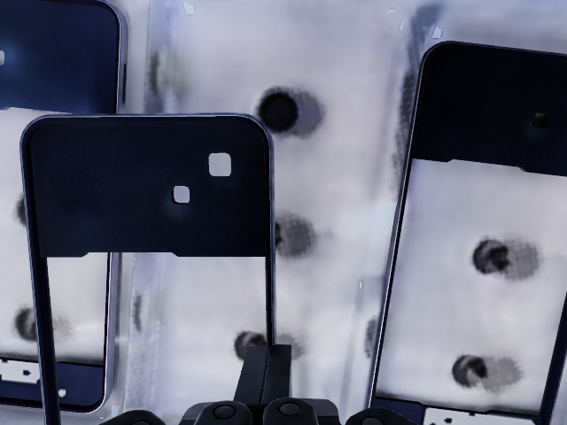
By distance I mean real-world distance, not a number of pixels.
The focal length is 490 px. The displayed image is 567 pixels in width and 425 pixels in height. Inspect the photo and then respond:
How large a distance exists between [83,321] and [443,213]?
6.08 inches

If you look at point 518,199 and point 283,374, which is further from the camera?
point 518,199

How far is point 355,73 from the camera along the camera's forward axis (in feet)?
0.613

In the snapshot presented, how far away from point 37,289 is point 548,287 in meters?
0.189

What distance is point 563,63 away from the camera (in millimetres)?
177

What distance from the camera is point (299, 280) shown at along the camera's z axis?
0.202 meters

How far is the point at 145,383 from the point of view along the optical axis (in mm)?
208

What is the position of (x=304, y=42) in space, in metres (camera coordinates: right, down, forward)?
(0.008, -0.064, 0.186)

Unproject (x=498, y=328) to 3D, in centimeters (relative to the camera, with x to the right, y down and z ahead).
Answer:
(8.9, 4.8, 20.1)

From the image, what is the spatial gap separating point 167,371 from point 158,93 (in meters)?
0.115

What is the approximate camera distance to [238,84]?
19.0 cm

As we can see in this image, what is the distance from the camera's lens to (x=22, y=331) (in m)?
0.211

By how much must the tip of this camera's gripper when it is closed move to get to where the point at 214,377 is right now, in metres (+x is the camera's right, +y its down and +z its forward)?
(-0.025, 0.019, 0.053)

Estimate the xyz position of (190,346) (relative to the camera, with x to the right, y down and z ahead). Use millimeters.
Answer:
(-39, 57, 209)

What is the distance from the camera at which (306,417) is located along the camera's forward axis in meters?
0.108

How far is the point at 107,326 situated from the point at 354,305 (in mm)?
100

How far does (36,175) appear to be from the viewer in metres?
0.151

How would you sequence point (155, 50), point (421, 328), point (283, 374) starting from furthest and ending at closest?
point (421, 328) → point (155, 50) → point (283, 374)

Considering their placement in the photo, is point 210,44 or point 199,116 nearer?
point 199,116

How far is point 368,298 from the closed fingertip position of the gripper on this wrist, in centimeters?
5.5

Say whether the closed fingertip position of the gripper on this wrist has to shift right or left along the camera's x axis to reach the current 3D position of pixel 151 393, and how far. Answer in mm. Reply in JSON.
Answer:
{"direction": "left", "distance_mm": 52}

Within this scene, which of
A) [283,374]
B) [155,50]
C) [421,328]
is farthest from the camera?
[421,328]

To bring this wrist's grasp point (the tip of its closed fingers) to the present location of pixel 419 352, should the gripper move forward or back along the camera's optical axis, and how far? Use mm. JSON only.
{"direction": "forward", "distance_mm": 46}

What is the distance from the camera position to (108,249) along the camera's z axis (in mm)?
154

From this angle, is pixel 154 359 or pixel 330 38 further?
pixel 154 359

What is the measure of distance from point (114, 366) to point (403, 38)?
17.6 centimetres

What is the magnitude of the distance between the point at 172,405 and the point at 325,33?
0.166 meters
